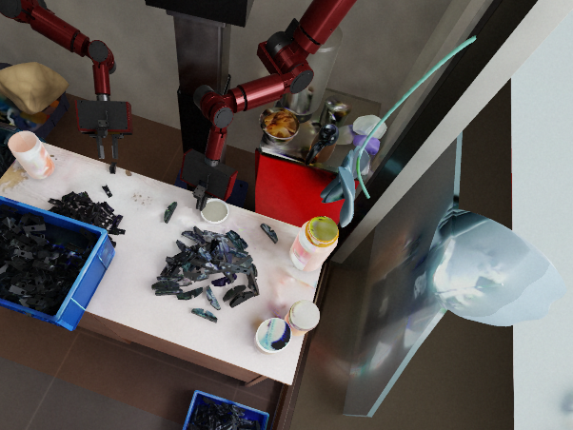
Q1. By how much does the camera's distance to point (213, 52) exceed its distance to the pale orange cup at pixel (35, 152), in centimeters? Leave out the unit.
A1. 18.6

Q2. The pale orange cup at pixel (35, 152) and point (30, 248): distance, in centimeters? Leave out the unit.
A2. 30.6

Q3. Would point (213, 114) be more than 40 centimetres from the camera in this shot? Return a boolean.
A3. true

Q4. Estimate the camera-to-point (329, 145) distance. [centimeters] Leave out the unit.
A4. 121.4

